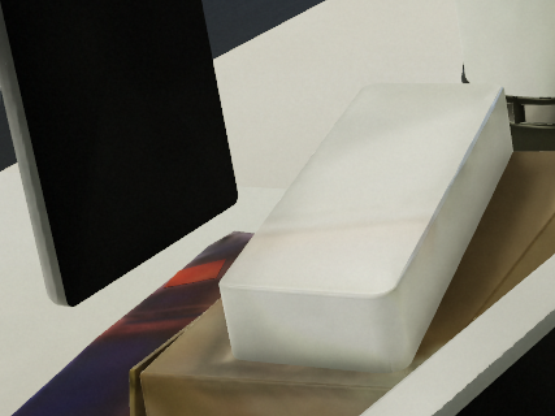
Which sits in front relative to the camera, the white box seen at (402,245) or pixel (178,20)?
pixel (178,20)

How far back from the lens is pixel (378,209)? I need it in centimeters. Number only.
74.9

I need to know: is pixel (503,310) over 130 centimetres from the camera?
no

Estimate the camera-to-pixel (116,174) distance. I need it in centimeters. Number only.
46.9

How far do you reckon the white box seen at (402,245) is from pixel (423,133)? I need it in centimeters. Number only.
12.5

